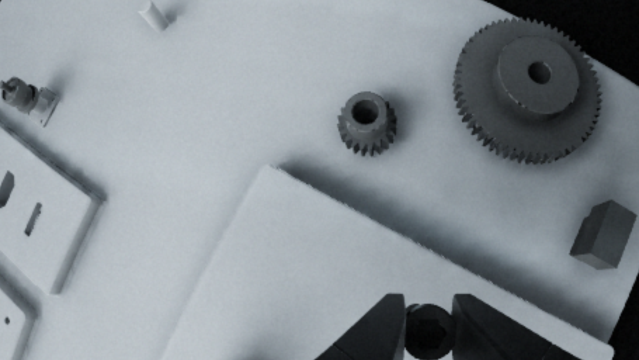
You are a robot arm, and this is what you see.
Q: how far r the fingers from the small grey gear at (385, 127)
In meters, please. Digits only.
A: 0.079
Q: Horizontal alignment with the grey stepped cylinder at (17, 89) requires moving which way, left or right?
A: left
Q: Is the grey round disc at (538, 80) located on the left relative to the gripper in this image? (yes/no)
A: no
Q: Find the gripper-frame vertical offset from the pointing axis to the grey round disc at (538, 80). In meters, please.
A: up by 0.056
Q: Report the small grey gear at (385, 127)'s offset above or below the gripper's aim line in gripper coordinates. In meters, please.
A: up by 0.037
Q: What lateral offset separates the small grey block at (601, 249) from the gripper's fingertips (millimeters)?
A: right by 65
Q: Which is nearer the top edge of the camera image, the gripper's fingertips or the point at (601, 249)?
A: the point at (601, 249)
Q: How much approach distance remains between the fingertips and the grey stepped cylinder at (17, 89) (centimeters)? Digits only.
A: 6.7
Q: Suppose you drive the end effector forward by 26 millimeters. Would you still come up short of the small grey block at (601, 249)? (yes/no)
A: yes
